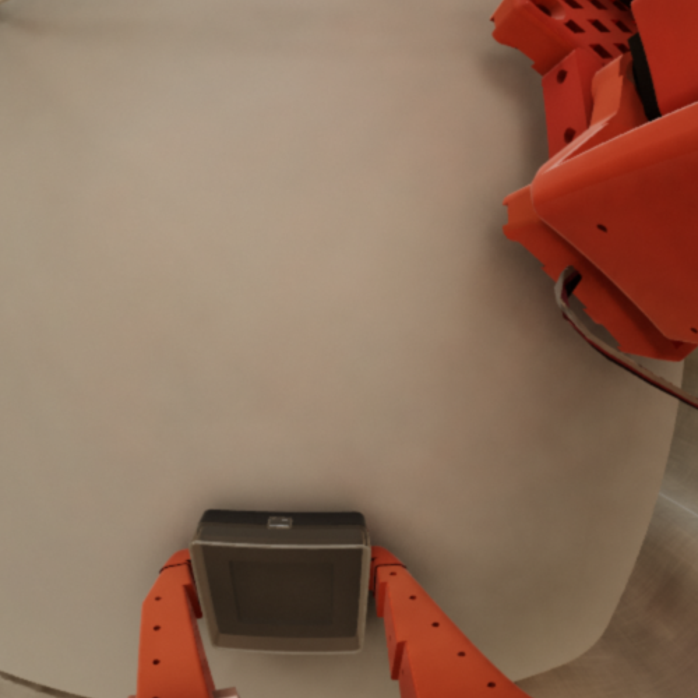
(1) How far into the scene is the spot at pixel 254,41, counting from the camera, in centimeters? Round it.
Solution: Approx. 8 centimeters.
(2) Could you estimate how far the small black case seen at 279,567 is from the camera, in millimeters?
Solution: Approx. 83 millimeters.
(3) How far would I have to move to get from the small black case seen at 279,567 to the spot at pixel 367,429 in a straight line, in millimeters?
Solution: Approx. 41 millimeters.
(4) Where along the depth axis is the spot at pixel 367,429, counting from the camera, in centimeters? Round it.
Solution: Approx. 10 centimeters.
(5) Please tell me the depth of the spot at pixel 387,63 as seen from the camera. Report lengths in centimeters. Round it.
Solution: Approx. 9 centimeters.
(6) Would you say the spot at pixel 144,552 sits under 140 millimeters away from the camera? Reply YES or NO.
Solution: YES.
